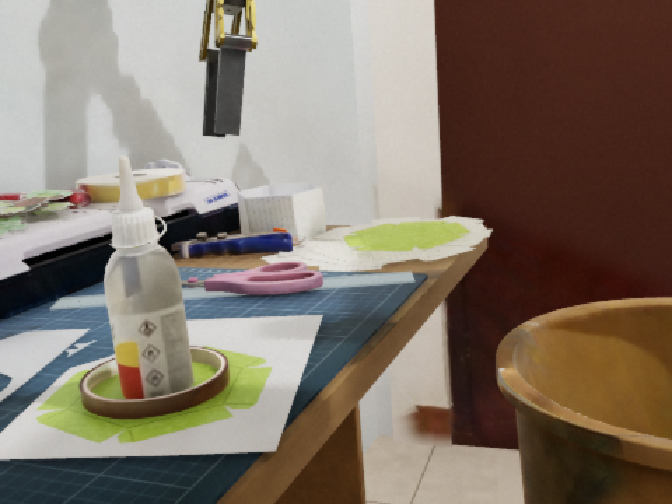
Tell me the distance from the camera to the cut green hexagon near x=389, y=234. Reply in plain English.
About 825 millimetres.

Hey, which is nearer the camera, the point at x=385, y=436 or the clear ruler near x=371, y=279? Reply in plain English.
The clear ruler near x=371, y=279 is in front.

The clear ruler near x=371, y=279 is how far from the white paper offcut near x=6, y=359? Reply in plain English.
The distance is about 295 millimetres.

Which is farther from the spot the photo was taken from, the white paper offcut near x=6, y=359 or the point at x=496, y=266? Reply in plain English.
It's the point at x=496, y=266.

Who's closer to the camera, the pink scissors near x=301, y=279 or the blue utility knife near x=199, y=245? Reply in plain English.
The nearer one is the pink scissors.

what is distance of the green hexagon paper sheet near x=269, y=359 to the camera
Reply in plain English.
That's 489 millimetres.

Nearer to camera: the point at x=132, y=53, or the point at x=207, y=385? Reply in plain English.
The point at x=207, y=385 is in front.

